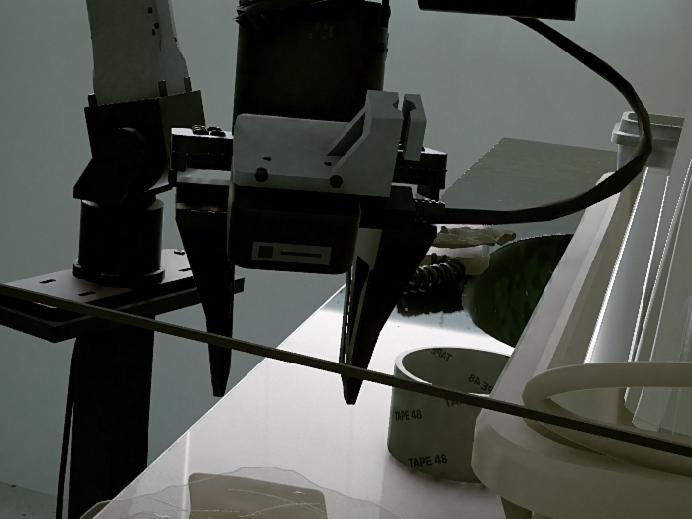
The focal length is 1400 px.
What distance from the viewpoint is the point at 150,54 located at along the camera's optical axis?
3.290 ft

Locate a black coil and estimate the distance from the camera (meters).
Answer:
[442, 265], 1.016 meters

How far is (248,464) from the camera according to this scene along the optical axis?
26.49 inches

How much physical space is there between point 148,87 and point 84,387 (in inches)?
9.61

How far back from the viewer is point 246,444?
0.70m

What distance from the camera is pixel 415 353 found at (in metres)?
0.72

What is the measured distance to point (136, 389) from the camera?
1087 mm

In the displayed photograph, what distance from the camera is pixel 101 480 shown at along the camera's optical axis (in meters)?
1.09

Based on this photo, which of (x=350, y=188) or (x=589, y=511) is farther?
(x=350, y=188)

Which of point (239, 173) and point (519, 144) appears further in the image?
point (519, 144)

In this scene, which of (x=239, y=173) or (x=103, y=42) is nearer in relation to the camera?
(x=239, y=173)

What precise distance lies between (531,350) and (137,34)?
0.68 m

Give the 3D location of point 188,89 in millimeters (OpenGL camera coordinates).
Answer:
(-117, 126, -1045)

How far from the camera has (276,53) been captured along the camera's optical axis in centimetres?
51.2

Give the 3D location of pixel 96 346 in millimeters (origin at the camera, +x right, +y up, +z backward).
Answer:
(-190, -66, -1069)

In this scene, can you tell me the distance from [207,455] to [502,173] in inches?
34.63

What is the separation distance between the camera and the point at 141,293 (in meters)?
1.05
